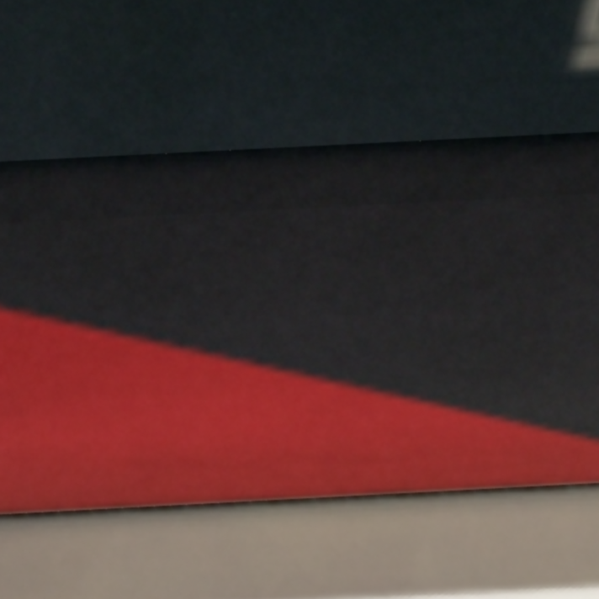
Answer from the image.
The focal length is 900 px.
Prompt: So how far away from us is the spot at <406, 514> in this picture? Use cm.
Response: 14.4 centimetres

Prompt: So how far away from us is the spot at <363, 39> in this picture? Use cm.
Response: 8.1 centimetres

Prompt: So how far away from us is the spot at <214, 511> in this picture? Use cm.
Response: 14.5 centimetres

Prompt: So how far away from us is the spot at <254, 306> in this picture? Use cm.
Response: 11.1 centimetres

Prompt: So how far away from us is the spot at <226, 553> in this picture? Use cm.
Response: 14.0 centimetres

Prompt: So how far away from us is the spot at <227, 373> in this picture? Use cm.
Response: 12.0 centimetres

